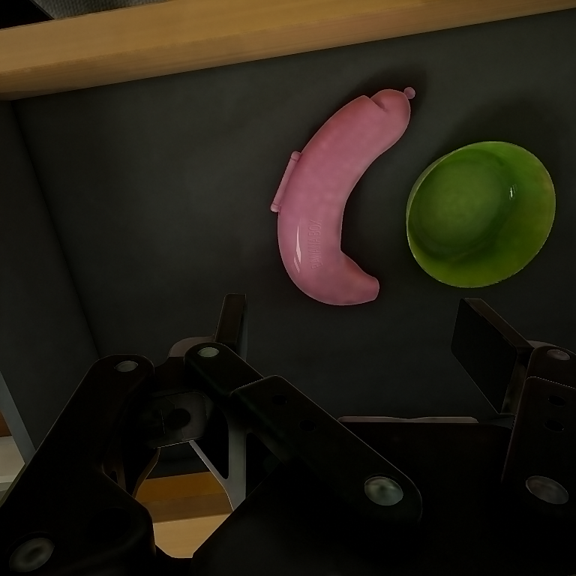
Please tell me the depth of the green bowl at (x=451, y=216) as seen from the camera. Answer in inches. Reply in plain English.
Answer: Approximately 16.6 inches.
In terms of distance from the camera, does pixel (x=540, y=347) exceed pixel (x=327, y=204)? Yes or no?
Answer: no
Find the distance between pixel (x=277, y=319) and the camera. Answer in inches. Reply in plain English.
Answer: That's 18.1 inches.
Looking at this photo, what's the depth of the pink curved toy at (x=334, y=177), in inches? Reply in plain English.
Answer: Around 14.2 inches.
